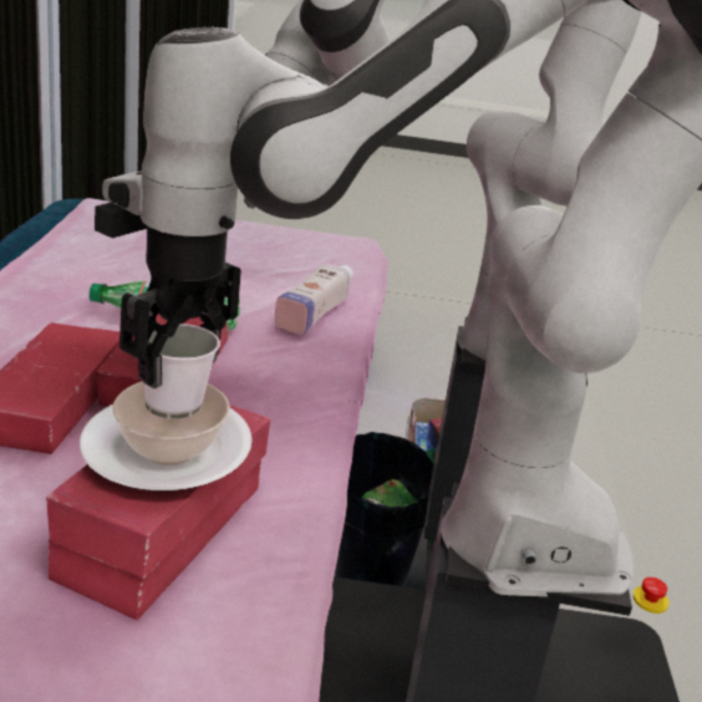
> For the red brick @ <51, 403> and the milk tea bottle @ <308, 299>, whose distance to the camera is larger?
the milk tea bottle
> Tell me whether pixel <101, 223> is closer to the camera than pixel <473, 453>.
yes
> Work out how far the milk tea bottle @ <308, 299> is from the red brick @ <51, 403>. Round it. Don't use digits.
forty-seven centimetres
> What depth does the camera see pixel <398, 698> at? Round it. Don't use digits.
one hundred fifty-seven centimetres
> what depth is pixel <690, 176> at
Round it. Don't use digits.
eighty-two centimetres
> Please tell me the depth of pixel <164, 673> as seen from the camera. Round it. Don't use digits.
eighty-six centimetres
> Would you say pixel <52, 398> is behind pixel <585, 681>, depth-wise, from the camera's view?
no
> Please estimate how far pixel <398, 698> lies from pixel <473, 453>. Round it. Don't use digits.
seventy-four centimetres
